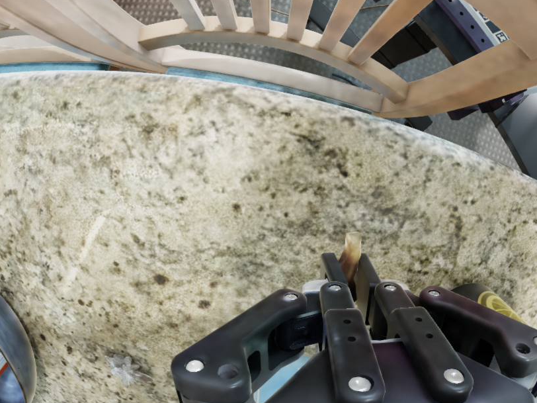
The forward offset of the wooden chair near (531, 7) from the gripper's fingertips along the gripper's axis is 1.6 centimeters.
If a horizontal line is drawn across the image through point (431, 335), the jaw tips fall above it.
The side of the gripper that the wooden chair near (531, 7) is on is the right.
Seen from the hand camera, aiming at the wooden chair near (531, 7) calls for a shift up.
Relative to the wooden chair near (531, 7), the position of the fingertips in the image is lower.
